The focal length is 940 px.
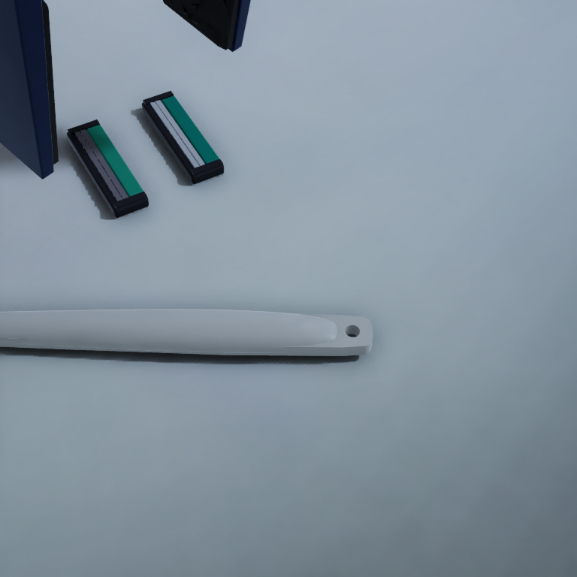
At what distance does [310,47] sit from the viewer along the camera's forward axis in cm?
33.0

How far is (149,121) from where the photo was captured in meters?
0.305

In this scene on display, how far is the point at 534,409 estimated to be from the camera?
24.3cm

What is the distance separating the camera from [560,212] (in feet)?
0.936

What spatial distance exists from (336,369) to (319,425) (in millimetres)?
18

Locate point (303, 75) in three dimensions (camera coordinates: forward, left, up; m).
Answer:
(0.321, -0.005, 0.073)

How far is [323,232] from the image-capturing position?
27.8 centimetres

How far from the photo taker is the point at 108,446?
233 mm

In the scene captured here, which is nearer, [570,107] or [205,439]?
[205,439]

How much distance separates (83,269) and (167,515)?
0.080 metres

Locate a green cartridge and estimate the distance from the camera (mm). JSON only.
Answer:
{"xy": [170, 128], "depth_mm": 296}

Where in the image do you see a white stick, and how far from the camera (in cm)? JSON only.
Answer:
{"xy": [189, 333], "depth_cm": 24.3}

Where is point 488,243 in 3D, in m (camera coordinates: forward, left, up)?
(0.277, -0.059, 0.013)

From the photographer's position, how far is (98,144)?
0.291 meters

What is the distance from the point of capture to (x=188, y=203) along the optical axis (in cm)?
28.3

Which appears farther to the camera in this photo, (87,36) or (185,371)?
(87,36)

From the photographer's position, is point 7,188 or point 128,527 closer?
point 128,527

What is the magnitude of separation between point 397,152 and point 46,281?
11.6 centimetres

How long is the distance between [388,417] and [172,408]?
0.181 feet
